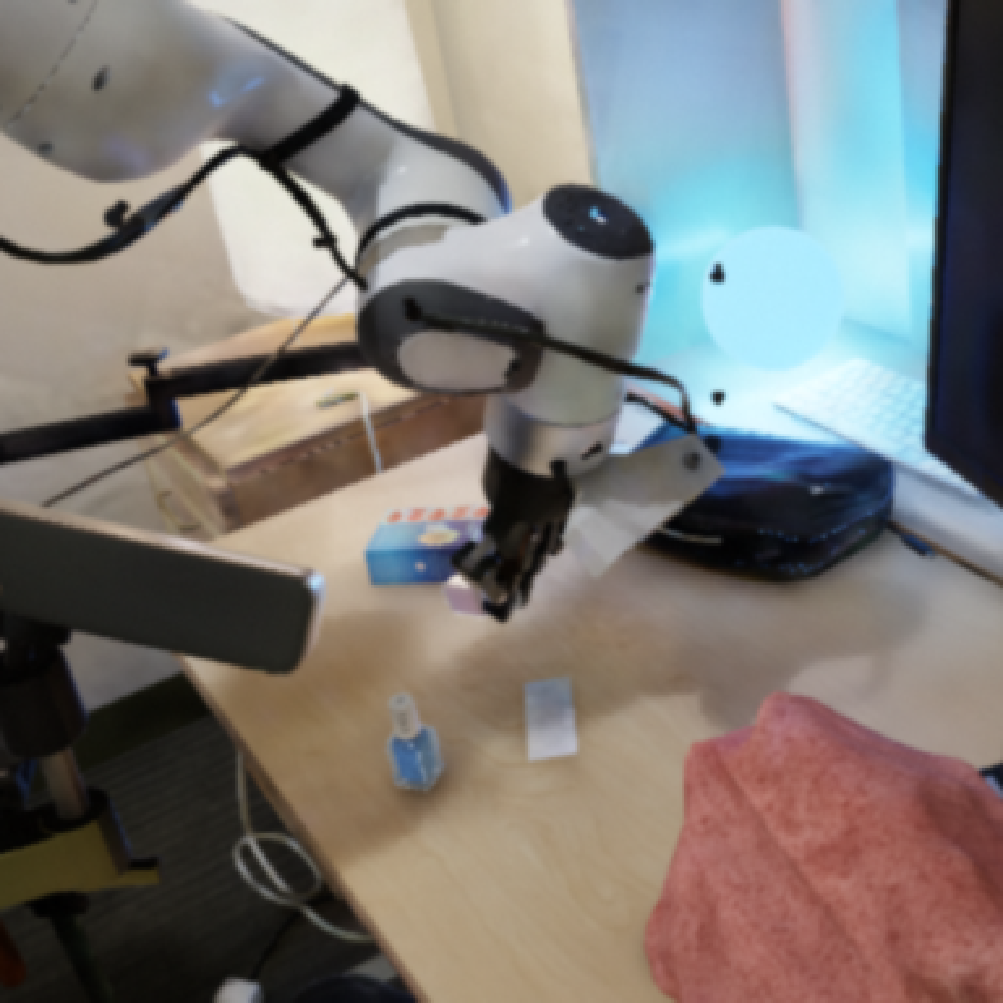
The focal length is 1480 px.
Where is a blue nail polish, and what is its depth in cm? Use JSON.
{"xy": [416, 764], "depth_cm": 102.5}
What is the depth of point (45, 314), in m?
2.12
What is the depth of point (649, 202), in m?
1.52
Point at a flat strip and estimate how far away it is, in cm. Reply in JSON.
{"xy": [547, 711], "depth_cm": 109.1}
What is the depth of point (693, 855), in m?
0.73
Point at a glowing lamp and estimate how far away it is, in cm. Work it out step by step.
Pixel: (787, 280)
Edge pixels: (773, 227), (773, 370)
Size in pixels = 370 - 227 = 143 px
True size ≈ 14.0 cm
Depth = focal length · true size / size in pixels = 1480 · 14.0 / 143 = 144.9 cm
